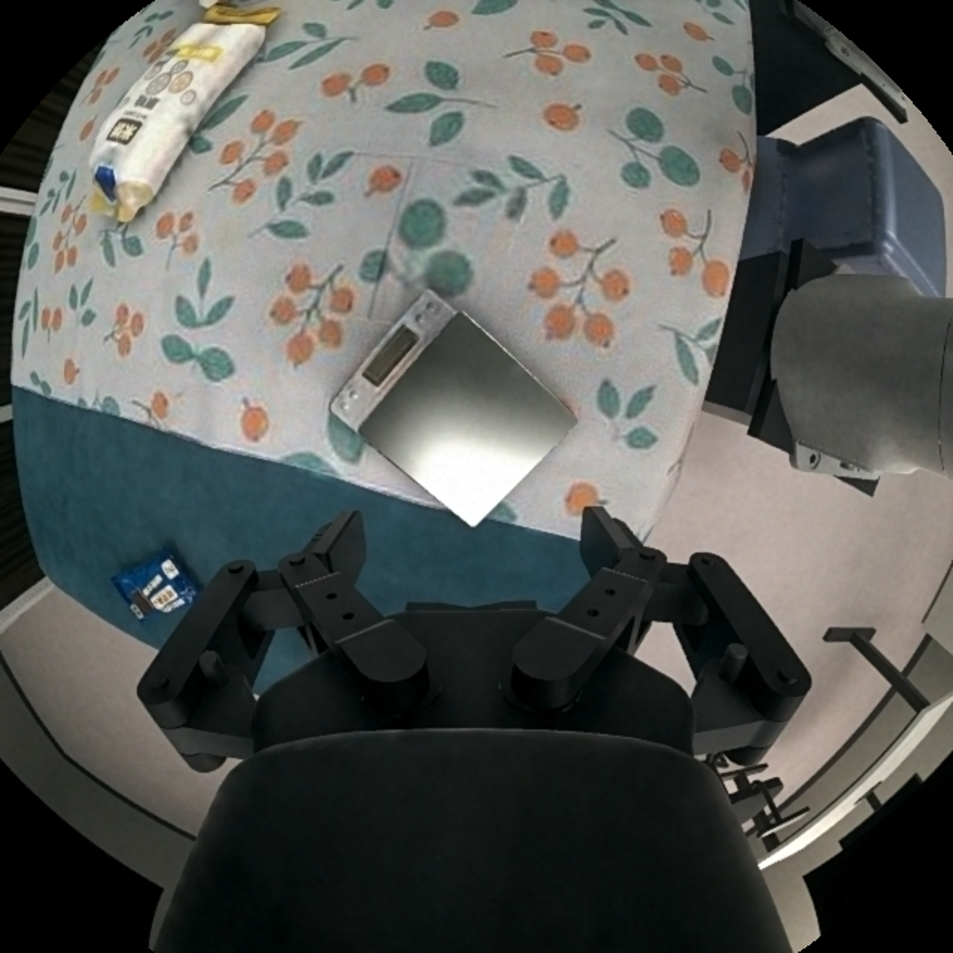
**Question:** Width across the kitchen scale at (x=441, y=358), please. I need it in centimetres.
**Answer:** Just about 12.4 centimetres.

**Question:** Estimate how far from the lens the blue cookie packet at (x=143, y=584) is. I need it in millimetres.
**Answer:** The camera is 268 millimetres from the blue cookie packet at (x=143, y=584).

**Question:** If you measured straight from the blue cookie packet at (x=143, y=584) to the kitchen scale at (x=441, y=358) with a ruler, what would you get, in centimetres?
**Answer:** Just about 33.9 centimetres.

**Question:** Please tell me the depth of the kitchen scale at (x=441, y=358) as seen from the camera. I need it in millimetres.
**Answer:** It's 223 millimetres away.

